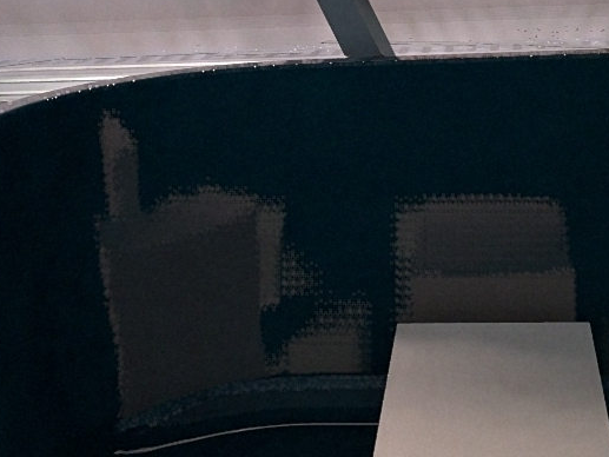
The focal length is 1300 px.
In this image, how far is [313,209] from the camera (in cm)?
23.5

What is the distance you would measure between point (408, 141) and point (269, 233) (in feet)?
0.100

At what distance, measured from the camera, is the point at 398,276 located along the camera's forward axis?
0.774 ft

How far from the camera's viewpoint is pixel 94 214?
0.222 meters

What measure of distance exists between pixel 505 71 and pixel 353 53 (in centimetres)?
4.3

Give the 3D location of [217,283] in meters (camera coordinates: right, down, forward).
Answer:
(-0.016, 0.010, 0.237)

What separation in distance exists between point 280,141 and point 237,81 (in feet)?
0.044

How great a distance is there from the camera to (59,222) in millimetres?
216

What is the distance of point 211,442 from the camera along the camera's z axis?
23.0 cm

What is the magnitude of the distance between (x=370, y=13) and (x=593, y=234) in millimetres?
73

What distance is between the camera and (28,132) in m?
0.208

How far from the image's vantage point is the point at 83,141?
0.716 feet

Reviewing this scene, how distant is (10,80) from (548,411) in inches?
18.64

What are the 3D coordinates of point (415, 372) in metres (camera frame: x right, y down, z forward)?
(0.017, 0.022, 0.197)

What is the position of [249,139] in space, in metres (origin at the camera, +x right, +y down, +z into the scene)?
(-0.010, -0.016, 0.232)

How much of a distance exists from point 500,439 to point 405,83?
76mm

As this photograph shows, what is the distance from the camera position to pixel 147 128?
8.88 inches

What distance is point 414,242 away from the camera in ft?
0.768
